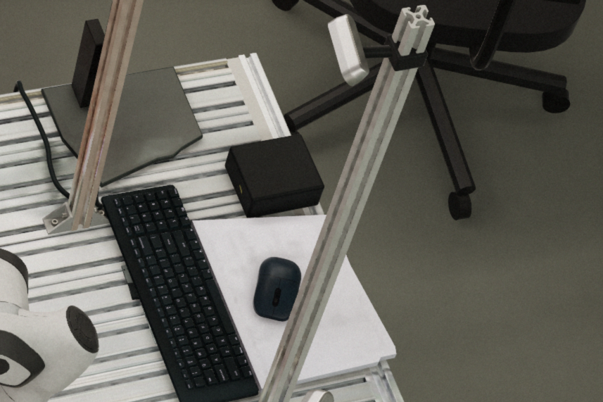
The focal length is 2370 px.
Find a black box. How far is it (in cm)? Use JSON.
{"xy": [272, 167], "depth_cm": 357.2}
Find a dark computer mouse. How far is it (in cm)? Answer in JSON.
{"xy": [274, 289], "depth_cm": 344.8}
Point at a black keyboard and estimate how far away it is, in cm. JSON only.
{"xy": [160, 273], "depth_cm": 345.7}
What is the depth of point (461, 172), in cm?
454.7
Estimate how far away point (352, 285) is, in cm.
351.9
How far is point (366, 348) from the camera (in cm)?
345.7
